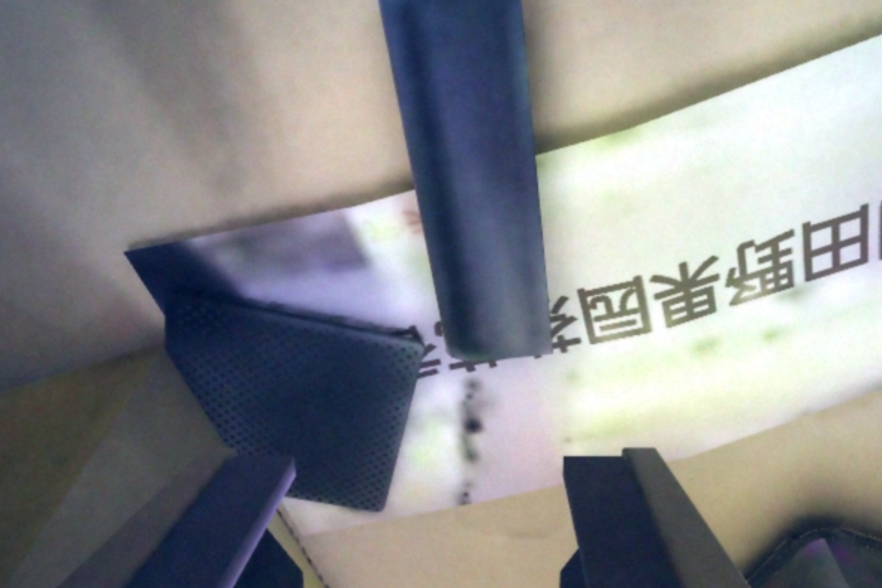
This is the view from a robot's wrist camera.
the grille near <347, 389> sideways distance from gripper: left 24 millimeters
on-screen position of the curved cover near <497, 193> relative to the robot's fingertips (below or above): above
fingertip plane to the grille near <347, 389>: 59 millimeters
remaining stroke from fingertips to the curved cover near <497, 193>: 40 millimeters
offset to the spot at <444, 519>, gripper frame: left 4 millimeters, then down 51 millimeters, then forward 79 millimeters
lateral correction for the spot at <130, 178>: left
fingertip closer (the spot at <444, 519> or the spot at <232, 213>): the spot at <232, 213>
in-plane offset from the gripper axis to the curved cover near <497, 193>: right 9 millimeters, then up 38 millimeters
